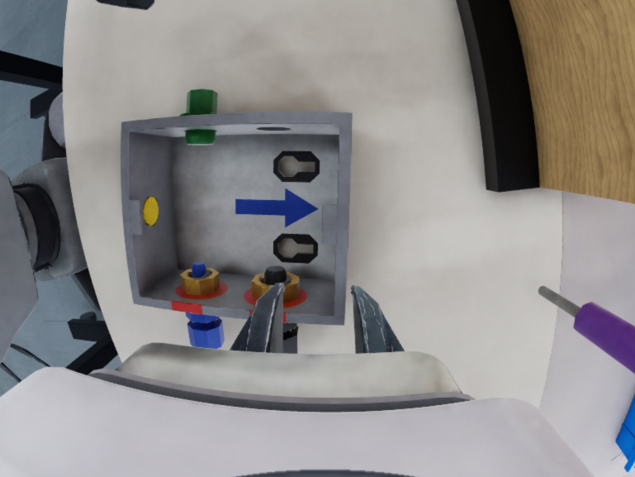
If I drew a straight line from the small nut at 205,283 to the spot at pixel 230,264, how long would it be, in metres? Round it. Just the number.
0.04
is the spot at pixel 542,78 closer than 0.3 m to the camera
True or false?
True
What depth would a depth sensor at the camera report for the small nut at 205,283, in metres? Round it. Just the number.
0.18
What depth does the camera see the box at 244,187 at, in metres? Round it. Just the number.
0.21
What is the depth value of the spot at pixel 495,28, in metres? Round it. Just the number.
0.15
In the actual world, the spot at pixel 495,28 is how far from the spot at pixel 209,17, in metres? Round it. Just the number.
0.20
